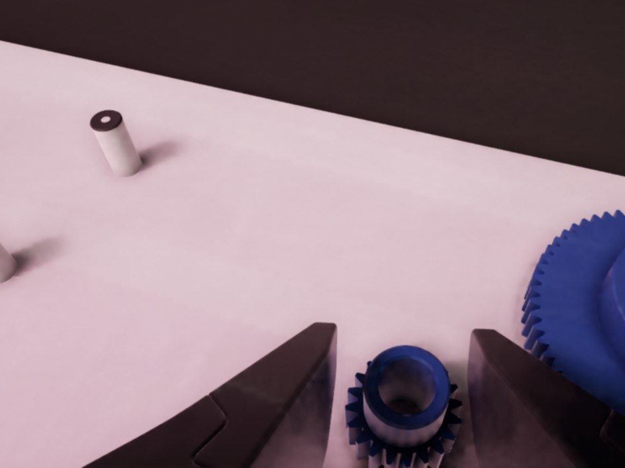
Compared with the jaws, the point at (257, 275) is off to the left.
The z-distance from the camera to the point at (257, 275) is 6 inches.
